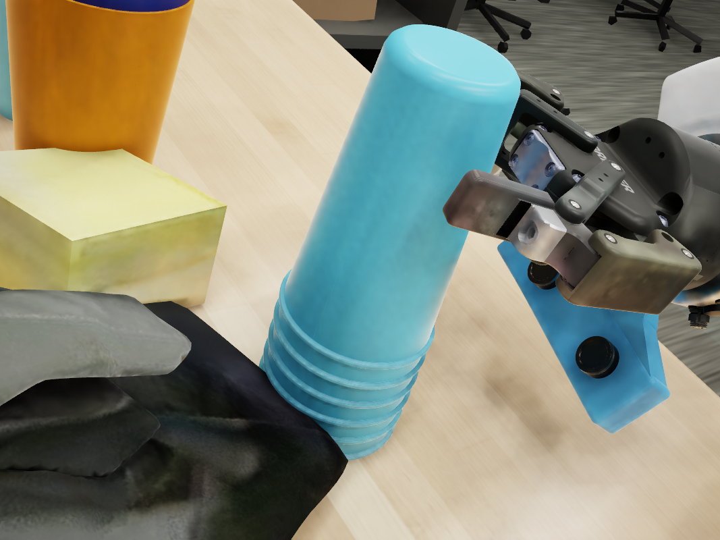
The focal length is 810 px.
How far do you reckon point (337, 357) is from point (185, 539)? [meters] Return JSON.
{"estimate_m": 0.104}
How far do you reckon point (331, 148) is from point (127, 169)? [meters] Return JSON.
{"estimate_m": 0.239}
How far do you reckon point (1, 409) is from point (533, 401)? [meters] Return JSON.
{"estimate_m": 0.292}
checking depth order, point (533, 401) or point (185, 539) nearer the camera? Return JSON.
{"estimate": "point (185, 539)"}
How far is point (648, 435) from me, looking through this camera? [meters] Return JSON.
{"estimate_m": 0.473}
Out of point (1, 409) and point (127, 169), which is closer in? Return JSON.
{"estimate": "point (1, 409)"}
